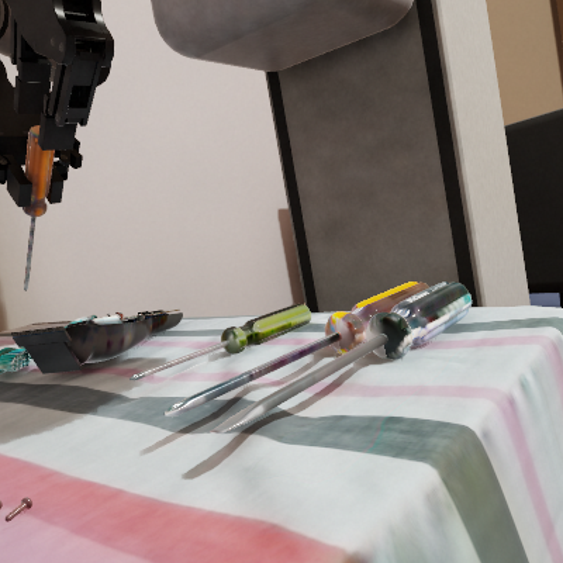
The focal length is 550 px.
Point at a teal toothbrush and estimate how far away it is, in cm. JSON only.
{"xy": [2, 359], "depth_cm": 37.0}
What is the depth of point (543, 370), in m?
0.219
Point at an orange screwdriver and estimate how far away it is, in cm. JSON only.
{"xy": [38, 206], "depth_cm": 35.8}
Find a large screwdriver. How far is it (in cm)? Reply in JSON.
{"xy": [338, 324], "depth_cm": 26.7}
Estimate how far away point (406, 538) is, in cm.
12.8
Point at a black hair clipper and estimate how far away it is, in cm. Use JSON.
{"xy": [127, 334], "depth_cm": 37.2}
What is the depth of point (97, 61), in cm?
27.7
